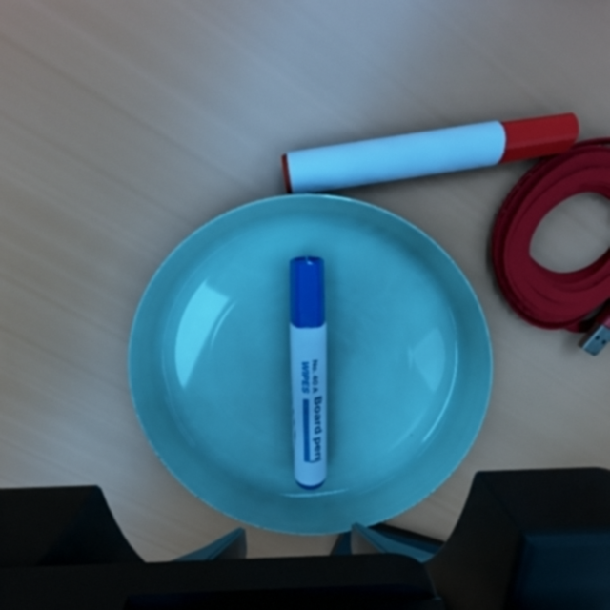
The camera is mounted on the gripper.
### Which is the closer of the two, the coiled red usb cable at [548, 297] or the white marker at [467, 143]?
That would be the white marker.

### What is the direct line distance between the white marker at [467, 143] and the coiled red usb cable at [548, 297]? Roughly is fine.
Straight line: 9 cm.

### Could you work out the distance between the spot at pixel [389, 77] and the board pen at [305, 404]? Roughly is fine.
Estimated: 16 cm.

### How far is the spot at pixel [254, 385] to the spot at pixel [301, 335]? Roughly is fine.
Roughly 5 cm in a straight line.

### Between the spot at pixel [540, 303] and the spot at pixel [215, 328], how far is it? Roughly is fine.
~17 cm

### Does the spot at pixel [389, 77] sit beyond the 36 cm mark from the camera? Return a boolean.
False

